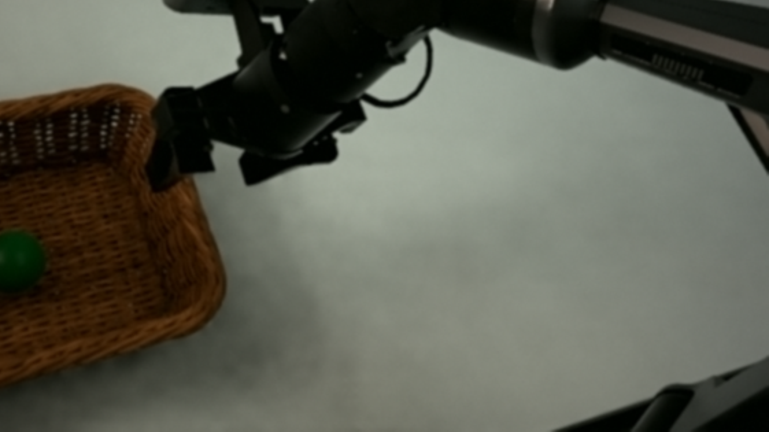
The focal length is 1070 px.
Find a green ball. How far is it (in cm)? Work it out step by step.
Location: (11, 251)
Opposite edges: (13, 230), (13, 294)
Span in the image = 294 − 230 = 64 px
Actual span ≈ 4.1 cm
Depth = focal length × actual span ÷ span in the image = 1070 × 4.1 ÷ 64 = 68.5 cm
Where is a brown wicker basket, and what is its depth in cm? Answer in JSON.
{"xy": [178, 214], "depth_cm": 74.5}
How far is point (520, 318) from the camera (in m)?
0.837
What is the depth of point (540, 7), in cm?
46.9
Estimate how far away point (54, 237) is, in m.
0.752
